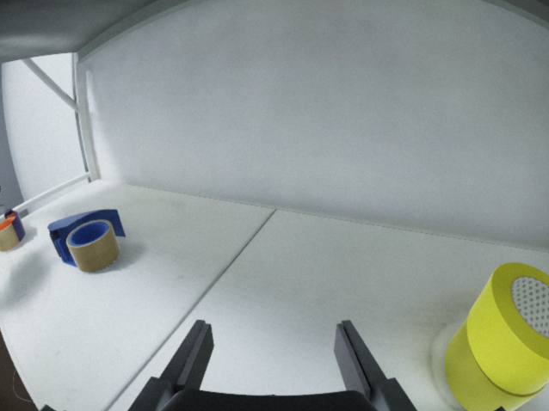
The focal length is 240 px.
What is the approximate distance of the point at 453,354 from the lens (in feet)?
0.487

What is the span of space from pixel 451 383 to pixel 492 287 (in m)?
0.099

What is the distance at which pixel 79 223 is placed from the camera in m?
0.333

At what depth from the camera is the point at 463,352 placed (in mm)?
133

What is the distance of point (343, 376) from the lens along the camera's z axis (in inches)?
2.97

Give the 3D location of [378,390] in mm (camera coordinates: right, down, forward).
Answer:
(30, 55, 50)

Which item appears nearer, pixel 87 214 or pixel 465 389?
pixel 465 389

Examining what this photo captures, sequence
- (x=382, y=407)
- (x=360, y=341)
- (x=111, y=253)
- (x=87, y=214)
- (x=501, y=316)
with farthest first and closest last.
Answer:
(x=87, y=214) → (x=111, y=253) → (x=501, y=316) → (x=360, y=341) → (x=382, y=407)

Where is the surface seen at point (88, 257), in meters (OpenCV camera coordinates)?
(-0.270, 0.075, 0.266)

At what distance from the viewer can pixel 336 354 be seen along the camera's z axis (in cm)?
9.0

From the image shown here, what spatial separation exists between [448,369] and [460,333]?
1.47 inches

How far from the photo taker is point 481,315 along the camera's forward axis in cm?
12.8

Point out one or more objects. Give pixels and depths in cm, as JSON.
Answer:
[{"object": "tan tape roll", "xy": [93, 255], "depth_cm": 27.0}, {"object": "beige tape roll", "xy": [6, 236], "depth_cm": 28.1}]

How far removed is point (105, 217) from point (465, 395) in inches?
21.41

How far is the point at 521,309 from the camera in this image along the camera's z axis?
0.436 feet

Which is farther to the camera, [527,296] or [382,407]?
[527,296]

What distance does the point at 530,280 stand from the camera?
0.407ft

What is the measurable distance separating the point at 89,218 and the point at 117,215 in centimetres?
6.7
